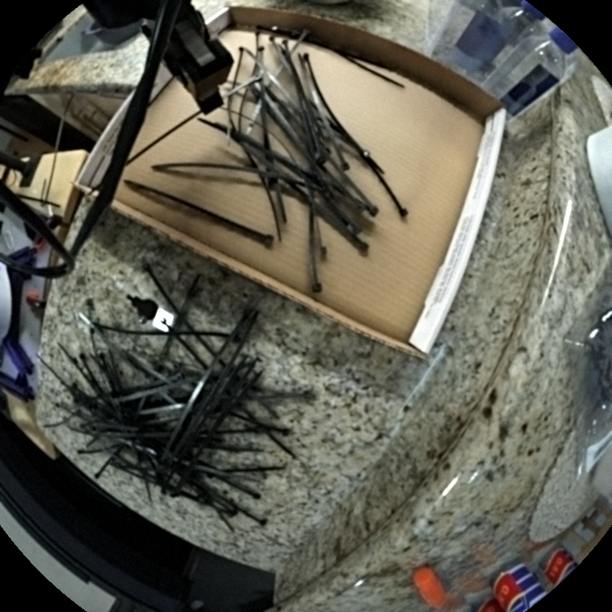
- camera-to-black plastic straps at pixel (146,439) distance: 0.223 meters.
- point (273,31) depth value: 0.207 meters.
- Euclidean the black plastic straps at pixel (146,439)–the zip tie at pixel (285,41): 0.493 meters.
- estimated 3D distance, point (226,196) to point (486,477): 0.327 meters.
